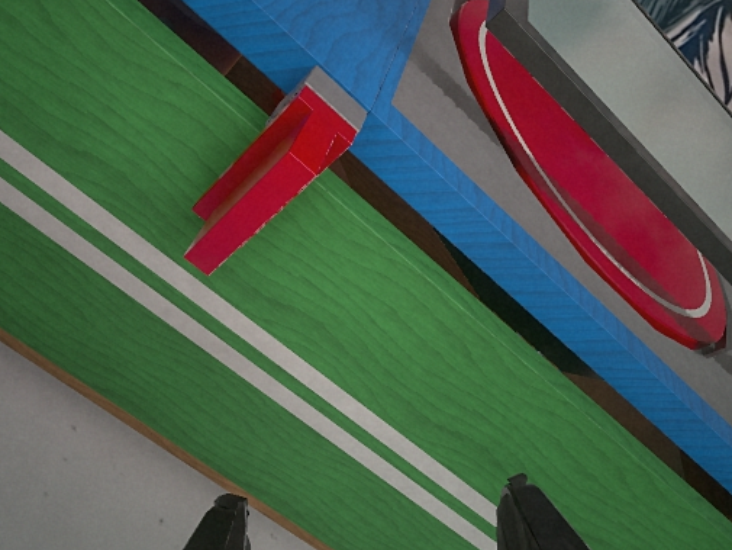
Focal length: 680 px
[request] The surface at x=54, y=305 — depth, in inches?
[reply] 8.1 in.
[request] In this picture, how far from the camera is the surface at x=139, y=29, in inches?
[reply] 5.6 in.
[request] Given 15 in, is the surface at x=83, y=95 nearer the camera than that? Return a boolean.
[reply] True
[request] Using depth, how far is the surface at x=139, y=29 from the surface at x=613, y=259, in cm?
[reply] 15.3 cm.
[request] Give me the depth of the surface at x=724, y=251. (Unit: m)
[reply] 0.174 m.
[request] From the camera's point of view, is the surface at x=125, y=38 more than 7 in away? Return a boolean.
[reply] False
